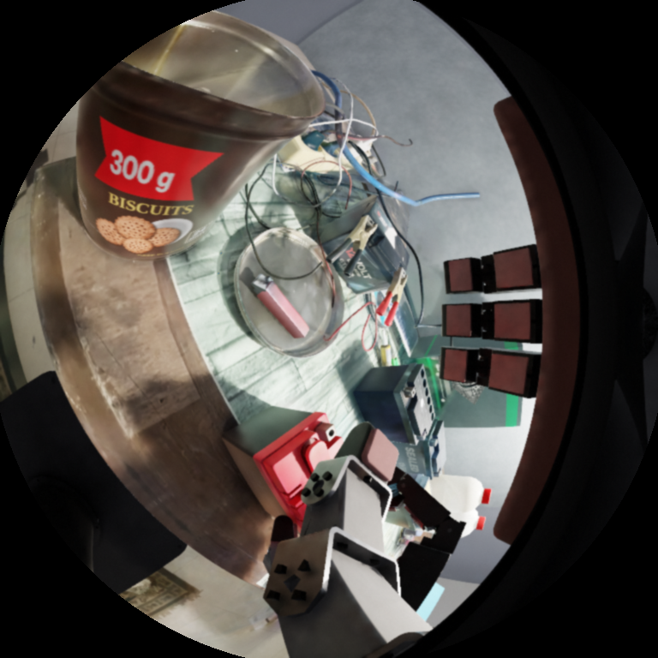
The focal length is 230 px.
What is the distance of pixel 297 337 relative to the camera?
0.865 feet

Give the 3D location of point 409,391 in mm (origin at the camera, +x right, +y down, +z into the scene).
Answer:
(108, 83, 291)

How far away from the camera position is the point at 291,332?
0.262 metres

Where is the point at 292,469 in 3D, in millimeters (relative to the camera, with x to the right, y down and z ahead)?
(-25, 96, 139)

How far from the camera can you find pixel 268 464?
5.18 inches

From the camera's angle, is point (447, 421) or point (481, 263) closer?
point (481, 263)

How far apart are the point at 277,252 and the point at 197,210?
0.146m

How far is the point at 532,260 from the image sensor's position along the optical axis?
102 millimetres

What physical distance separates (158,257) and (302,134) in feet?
0.891

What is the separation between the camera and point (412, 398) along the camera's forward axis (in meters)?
0.310

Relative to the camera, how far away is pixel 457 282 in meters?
0.155

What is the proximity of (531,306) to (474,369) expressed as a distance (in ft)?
0.215

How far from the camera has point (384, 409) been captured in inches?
12.59

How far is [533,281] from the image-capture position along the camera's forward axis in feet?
0.337

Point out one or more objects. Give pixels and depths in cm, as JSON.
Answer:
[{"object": "blue hose", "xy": [367, 177], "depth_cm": 29.4}, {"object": "black-handled clamp", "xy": [358, 232], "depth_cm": 25.4}, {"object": "dark battery", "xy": [387, 408], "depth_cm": 31.5}, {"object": "brown biscuit tin", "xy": [170, 144], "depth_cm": 6.0}]

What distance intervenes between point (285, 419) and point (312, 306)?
0.503 feet

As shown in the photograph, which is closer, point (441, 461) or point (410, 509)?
point (410, 509)

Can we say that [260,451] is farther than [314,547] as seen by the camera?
Yes
